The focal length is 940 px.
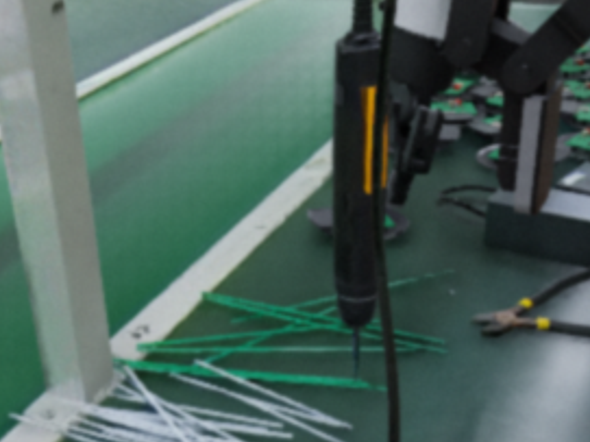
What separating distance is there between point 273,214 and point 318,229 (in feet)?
0.176

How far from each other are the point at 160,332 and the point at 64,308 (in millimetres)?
139

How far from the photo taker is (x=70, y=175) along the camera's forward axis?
0.623 m

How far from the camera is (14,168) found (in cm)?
61.2

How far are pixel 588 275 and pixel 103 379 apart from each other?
433 millimetres

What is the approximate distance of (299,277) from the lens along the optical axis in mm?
867

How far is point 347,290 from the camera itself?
0.603 metres

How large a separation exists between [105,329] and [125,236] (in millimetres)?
282

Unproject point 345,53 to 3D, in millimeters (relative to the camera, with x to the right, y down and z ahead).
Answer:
(27, -92, 541)

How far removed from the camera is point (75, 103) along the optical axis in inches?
24.30

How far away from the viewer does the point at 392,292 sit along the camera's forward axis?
33.03 inches

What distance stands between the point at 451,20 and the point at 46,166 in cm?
37.6

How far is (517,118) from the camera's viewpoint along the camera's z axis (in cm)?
29.4

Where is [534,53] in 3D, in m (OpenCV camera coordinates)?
(0.067, -0.047, 0.279)

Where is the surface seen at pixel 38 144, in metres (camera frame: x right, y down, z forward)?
(-0.164, -0.048, 0.596)

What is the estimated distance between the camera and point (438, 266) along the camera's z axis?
2.893 feet

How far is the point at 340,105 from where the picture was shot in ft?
1.821
